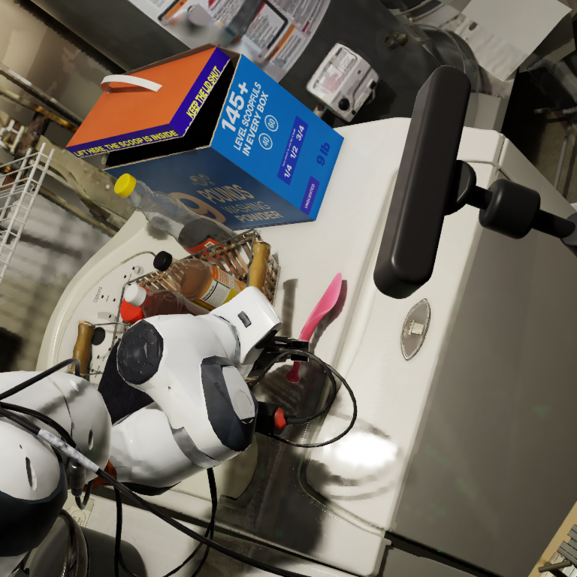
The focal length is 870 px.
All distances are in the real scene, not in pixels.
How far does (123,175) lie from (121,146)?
0.191 ft

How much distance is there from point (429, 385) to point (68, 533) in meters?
0.546

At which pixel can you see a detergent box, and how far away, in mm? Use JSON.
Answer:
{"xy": [200, 147], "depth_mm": 1278}

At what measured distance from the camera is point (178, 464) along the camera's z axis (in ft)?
3.126

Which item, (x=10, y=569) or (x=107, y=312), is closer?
(x=10, y=569)

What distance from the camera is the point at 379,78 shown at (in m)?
1.761

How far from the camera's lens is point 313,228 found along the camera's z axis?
1402 mm

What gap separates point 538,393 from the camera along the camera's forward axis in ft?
4.614

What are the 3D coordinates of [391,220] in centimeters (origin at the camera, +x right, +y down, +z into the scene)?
(6.7, -4.5, 56.8)

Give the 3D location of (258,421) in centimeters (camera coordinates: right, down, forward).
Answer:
(-3.7, 16.2, 105.1)

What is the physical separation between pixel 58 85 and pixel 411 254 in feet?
5.063

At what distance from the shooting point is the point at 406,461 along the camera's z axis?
118.0 centimetres

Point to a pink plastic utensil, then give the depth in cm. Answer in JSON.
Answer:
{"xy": [329, 298], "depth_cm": 126.4}

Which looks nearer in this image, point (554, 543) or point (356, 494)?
point (554, 543)

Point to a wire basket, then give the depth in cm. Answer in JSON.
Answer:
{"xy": [258, 279], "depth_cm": 121.5}

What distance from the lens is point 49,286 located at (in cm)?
186.3

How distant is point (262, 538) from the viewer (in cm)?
119.3

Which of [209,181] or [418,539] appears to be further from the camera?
[209,181]

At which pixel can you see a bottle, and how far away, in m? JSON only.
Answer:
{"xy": [156, 212], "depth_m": 1.417}

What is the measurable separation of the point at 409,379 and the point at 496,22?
1172 mm

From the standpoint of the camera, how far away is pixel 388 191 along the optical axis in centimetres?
134.0
